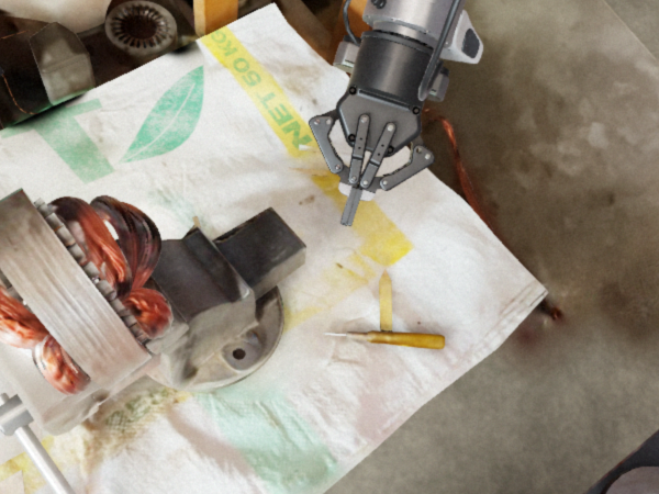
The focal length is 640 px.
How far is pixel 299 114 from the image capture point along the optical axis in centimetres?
83.1

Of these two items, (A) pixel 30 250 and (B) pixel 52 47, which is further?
(B) pixel 52 47

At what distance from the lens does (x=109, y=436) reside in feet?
2.041

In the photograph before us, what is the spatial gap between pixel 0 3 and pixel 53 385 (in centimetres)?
65.0

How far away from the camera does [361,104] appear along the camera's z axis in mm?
605

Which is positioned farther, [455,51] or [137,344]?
[455,51]

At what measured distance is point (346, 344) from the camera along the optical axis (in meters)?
0.696

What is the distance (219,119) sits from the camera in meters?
0.811

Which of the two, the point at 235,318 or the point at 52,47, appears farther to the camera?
the point at 52,47

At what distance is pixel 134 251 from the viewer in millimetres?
465

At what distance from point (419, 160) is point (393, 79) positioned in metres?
0.081

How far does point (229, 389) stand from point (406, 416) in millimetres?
185

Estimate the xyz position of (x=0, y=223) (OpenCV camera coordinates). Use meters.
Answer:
(-0.205, -0.015, 0.411)

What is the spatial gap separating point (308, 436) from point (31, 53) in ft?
2.171

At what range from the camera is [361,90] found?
60.1 cm

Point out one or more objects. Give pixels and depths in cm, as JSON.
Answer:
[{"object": "motor stator", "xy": [58, 298], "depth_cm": 39.7}, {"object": "grey block", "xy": [64, 70], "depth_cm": 83.5}, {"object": "small stator core", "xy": [115, 38], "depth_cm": 92.3}, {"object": "yellow handled screwdriver", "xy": [393, 339], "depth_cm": 69.1}]

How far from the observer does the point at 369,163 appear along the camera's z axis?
61.0cm

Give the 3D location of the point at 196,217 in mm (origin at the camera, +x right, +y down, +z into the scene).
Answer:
(-151, -33, 740)
